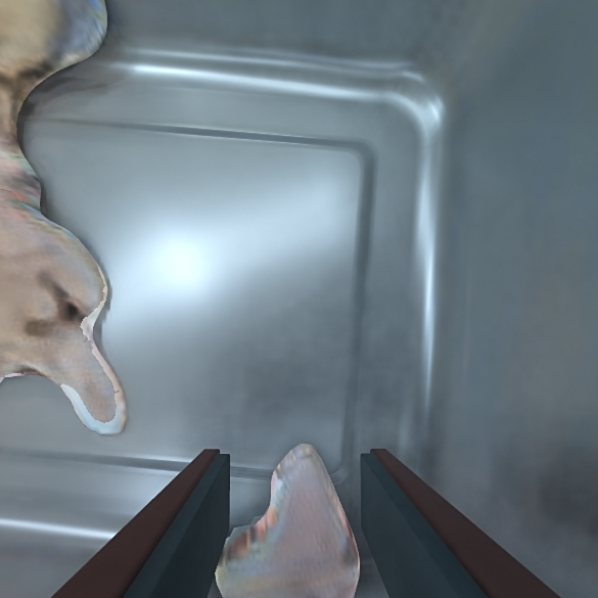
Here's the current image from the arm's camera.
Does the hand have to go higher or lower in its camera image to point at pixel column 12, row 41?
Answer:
Up
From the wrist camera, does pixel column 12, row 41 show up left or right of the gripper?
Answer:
Left
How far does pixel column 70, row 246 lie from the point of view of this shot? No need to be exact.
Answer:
Approximately 3 inches
